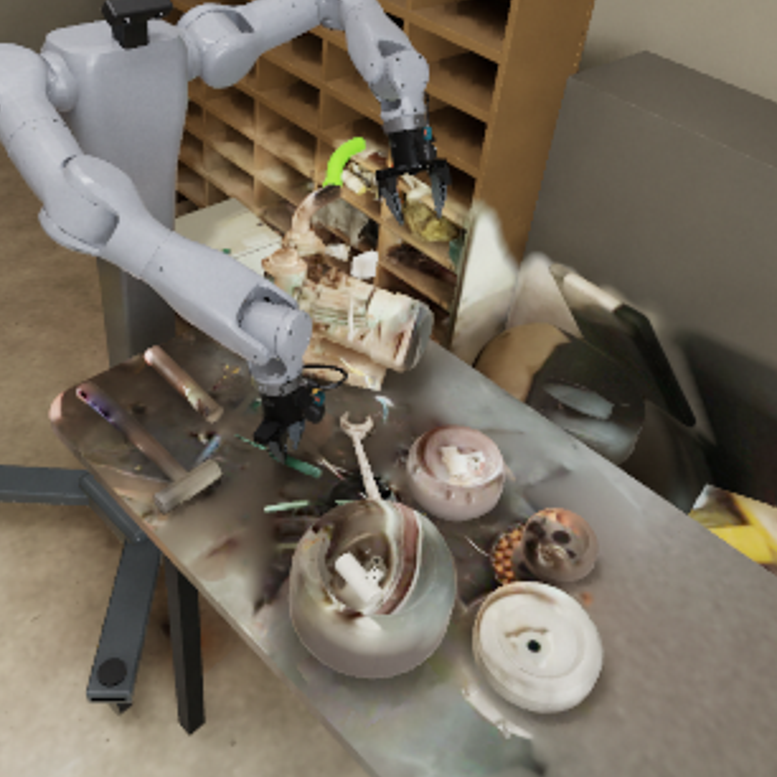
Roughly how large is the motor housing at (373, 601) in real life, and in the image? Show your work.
True size ≈ 22.6 cm
Edges: (373, 500), (373, 677)
Size in pixels = 677 - 500 = 177 px
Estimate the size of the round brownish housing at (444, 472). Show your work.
True size ≈ 15.4 cm
Edges: (406, 472), (504, 472)
Size in pixels = 504 - 406 = 98 px
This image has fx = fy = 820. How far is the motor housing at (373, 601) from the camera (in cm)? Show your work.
Depth = focal length × true size / size in pixels = 820 × 22.6 / 177 = 104.7 cm
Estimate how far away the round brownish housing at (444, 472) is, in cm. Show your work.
Depth = focal length × true size / size in pixels = 820 × 15.4 / 98 = 128.9 cm
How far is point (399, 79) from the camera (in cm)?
140.6
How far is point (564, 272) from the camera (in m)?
2.05
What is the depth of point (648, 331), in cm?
194.2
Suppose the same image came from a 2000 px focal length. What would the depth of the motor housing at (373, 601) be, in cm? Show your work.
Depth = focal length × true size / size in pixels = 2000 × 22.6 / 177 = 255.4 cm
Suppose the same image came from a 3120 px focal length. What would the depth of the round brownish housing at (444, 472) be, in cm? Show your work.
Depth = focal length × true size / size in pixels = 3120 × 15.4 / 98 = 490.3 cm
